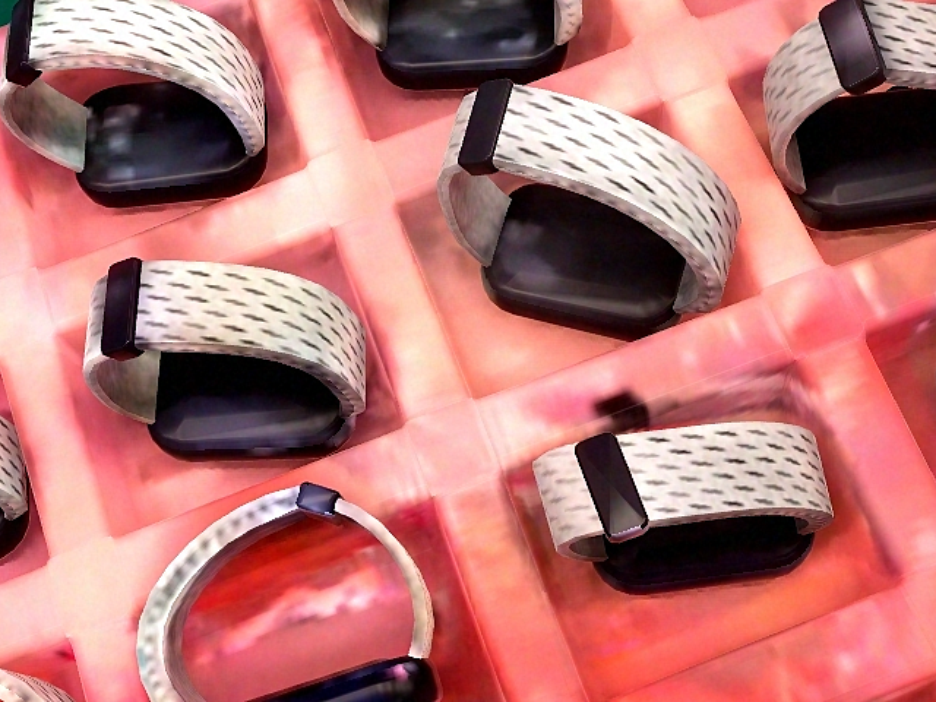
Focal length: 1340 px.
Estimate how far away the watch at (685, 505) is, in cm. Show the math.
Real span ≈ 6.3 cm
Edges: (548, 523), (827, 488)
Apparent span = sqrt((827 - 548)^2 + (523 - 488)^2) = 281 px
Depth = focal length * real span / apparent span = 1340 * 6.3 / 281 = 30.0 cm
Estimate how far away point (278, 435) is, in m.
0.33
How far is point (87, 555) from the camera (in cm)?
31.1
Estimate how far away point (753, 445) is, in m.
0.29
